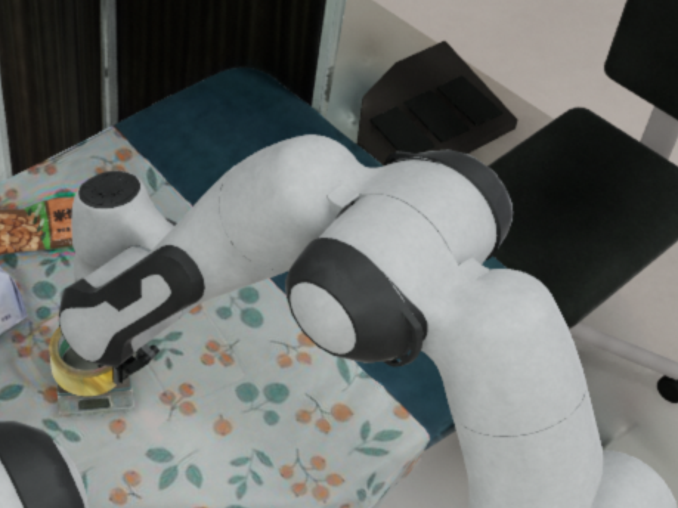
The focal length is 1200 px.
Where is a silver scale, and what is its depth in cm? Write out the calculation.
Location: (126, 397)
Edges: (57, 400), (132, 393)
Apparent size = √((132 - 57)² + (400 - 393)²) = 75 px
Physical size ≈ 9.8 cm
Depth = focal length × physical size / apparent size = 1200 × 9.8 / 75 = 156.8 cm
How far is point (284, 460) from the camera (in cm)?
151.6
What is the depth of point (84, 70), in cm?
233.2
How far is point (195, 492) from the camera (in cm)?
148.4
